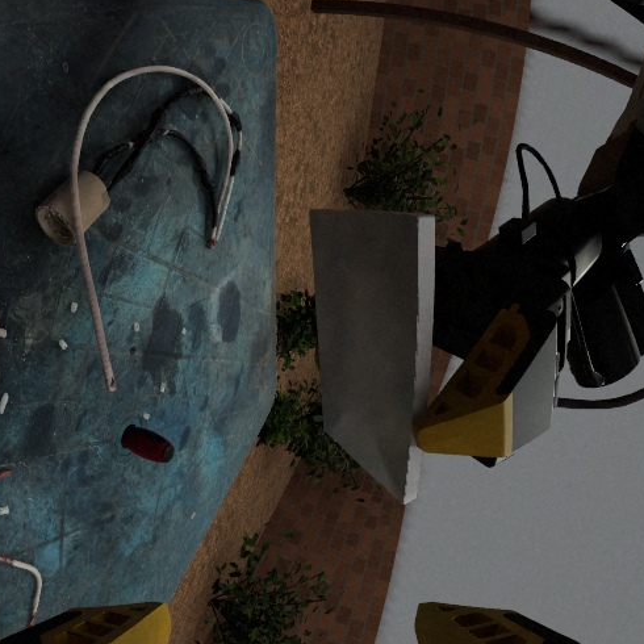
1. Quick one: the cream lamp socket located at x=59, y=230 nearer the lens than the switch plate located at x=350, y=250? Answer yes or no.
No.
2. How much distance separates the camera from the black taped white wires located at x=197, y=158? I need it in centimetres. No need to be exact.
It's 35 cm away.
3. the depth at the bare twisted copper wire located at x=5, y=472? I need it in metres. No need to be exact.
Depth: 0.19 m.
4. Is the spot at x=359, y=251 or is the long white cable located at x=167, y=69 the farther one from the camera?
The long white cable located at x=167, y=69 sits farther back.
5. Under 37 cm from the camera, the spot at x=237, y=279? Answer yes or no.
No.
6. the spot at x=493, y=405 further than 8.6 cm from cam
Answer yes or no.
Yes.
